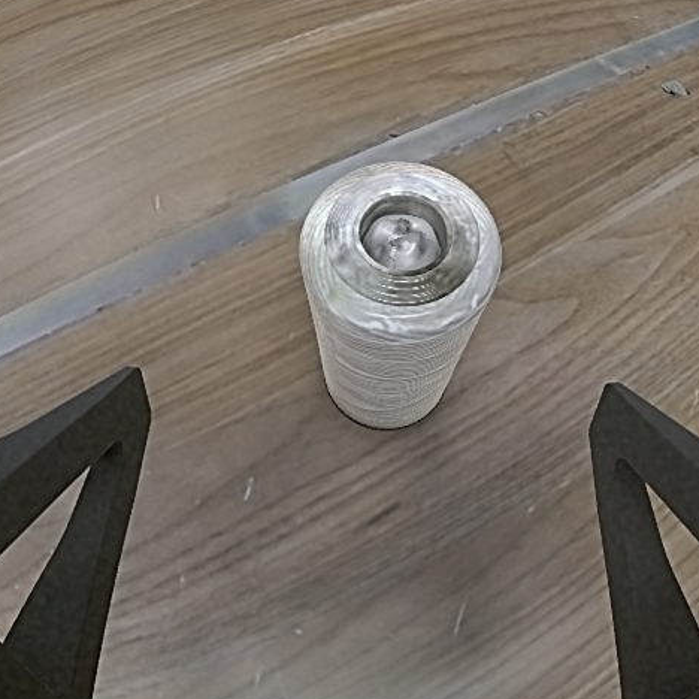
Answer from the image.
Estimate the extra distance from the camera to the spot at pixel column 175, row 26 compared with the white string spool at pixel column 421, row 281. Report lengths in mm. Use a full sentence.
The spot at pixel column 175, row 26 is more remote from the camera than the white string spool at pixel column 421, row 281 by 172 mm.
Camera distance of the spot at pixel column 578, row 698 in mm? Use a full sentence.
The spot at pixel column 578, row 698 lies at roughly 188 mm from the camera.
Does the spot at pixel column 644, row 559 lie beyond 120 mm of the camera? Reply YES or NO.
NO.
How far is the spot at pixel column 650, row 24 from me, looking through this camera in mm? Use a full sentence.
The depth of the spot at pixel column 650, row 24 is 304 mm.
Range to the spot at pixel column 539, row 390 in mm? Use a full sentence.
Measured from the camera, the spot at pixel column 539, row 390 is 229 mm away.
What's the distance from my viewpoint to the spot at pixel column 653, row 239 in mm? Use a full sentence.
The distance from the camera to the spot at pixel column 653, row 239 is 251 mm.
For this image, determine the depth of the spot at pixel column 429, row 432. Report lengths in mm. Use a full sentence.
In this image, the depth of the spot at pixel column 429, row 432 is roughly 225 mm.
